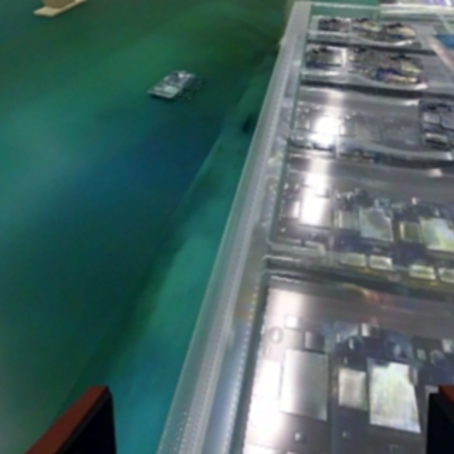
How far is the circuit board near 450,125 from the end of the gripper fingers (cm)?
Roughly 21.9 centimetres.
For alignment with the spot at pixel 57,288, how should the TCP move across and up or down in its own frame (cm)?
Left by 14.7 centimetres and down by 1.4 centimetres.
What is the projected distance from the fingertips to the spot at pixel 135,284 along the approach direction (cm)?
Roughly 13.3 centimetres.
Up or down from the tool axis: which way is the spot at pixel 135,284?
Down.
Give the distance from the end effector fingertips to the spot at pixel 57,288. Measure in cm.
Roughly 19.6 centimetres.
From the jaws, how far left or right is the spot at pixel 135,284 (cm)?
Left by 9.4 centimetres.
